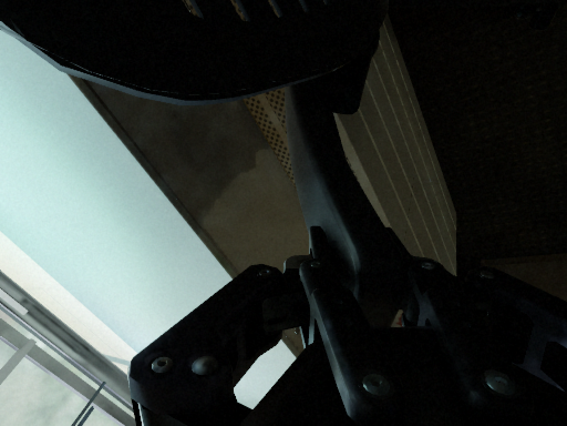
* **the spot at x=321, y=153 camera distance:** 177 mm
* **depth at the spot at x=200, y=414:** 78 mm
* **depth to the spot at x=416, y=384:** 79 mm
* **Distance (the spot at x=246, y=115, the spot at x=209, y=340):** 392 mm
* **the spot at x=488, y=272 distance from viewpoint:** 121 mm
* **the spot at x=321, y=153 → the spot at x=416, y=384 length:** 120 mm
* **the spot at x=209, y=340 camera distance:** 90 mm
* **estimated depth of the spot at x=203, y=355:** 85 mm
